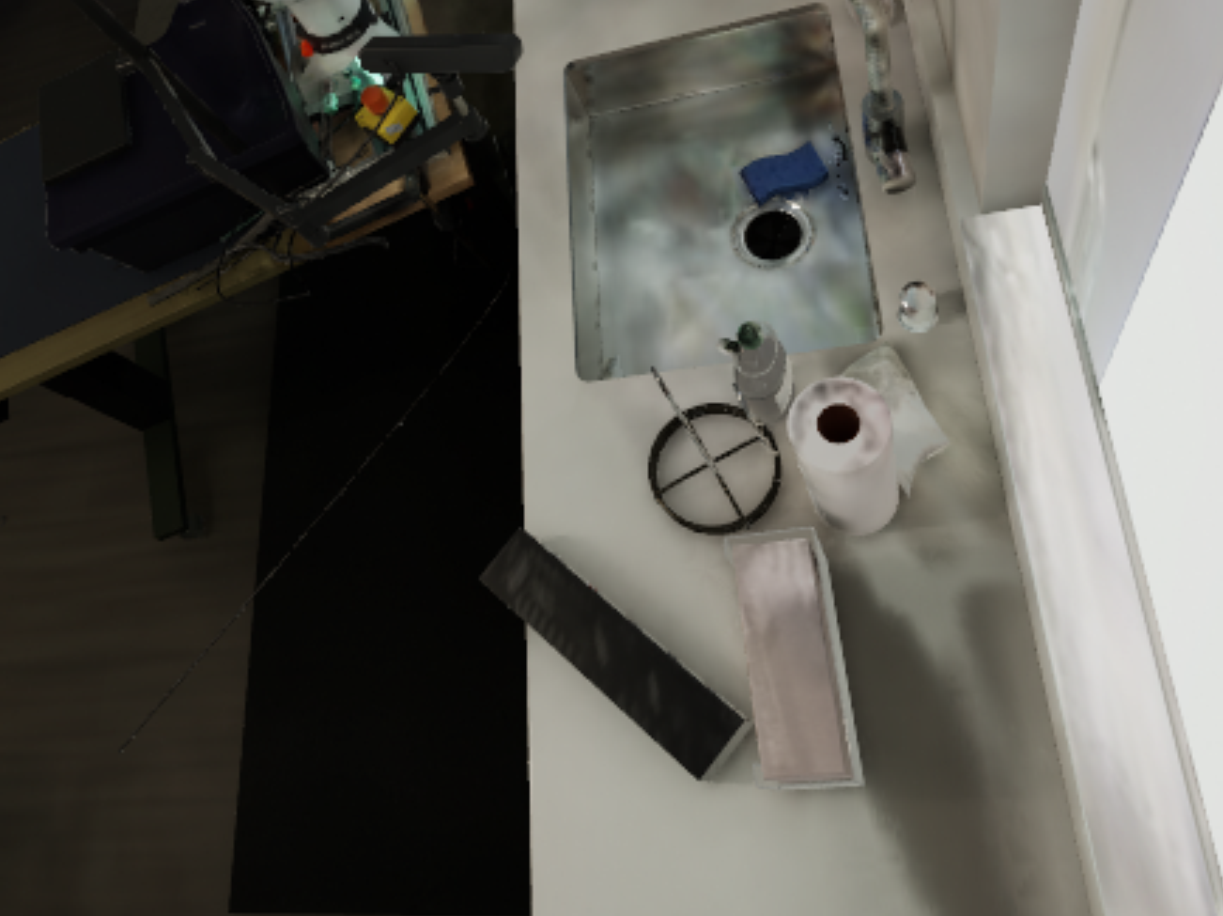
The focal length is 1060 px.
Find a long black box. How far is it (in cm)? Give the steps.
Location: (714, 731)
Edge pixels: (496, 555), (729, 755)
Size in pixels = √((729 − 496)² + (755 − 555)²) = 307 px
Real size ≈ 36.3 cm
Distance from the camera = focal length × real size / size in pixels = 1060 × 36.3 / 307 = 125.3 cm
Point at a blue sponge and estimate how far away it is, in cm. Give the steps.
Location: (798, 170)
Edge pixels: (747, 187), (819, 160)
Size in pixels = √((819 − 747)² + (187 − 160)²) = 77 px
Real size ≈ 11.6 cm
Distance from the camera = focal length × real size / size in pixels = 1060 × 11.6 / 77 = 159.7 cm
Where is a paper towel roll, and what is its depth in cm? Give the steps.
Location: (824, 421)
Edge pixels: (797, 461), (892, 452)
Size in pixels = √((892 − 797)² + (461 − 452)²) = 95 px
Real size ≈ 9.2 cm
Distance from the camera = focal length × real size / size in pixels = 1060 × 9.2 / 95 = 102.7 cm
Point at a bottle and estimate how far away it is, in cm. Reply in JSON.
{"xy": [762, 362], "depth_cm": 120.5}
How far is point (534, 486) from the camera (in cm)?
144.5
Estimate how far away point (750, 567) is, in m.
1.13
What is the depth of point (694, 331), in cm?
163.3
